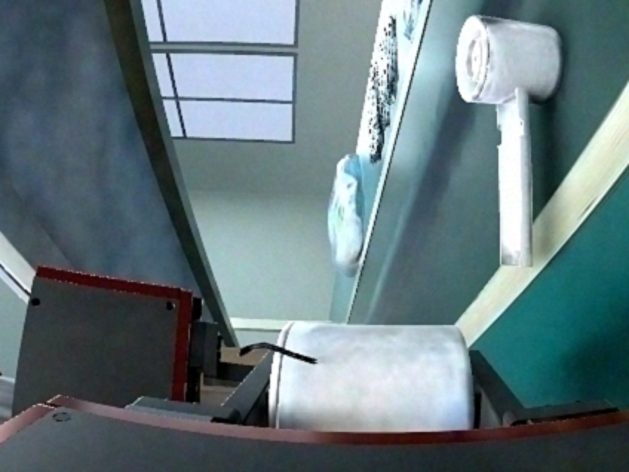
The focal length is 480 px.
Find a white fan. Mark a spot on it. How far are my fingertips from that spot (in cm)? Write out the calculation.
Where the fingertips would meet: pixel (374, 389), depth ~ 16.0 cm
White fan: pixel (531, 48), depth ~ 27.9 cm
Forward = object depth - fingertip depth = 27.9 - 16.0 = 11.9 cm
Right of the fingertips ~ 9.5 cm
Down from the fingertips ~ -15.4 cm
Total distance = sqrt(forward**2 + right**2 + down**2) = sqrt(11.9**2 + 9.5**2 + (-15.4)**2) = 21.7 cm
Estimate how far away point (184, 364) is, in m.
0.20
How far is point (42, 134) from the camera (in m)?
0.41
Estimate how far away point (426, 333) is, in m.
0.14
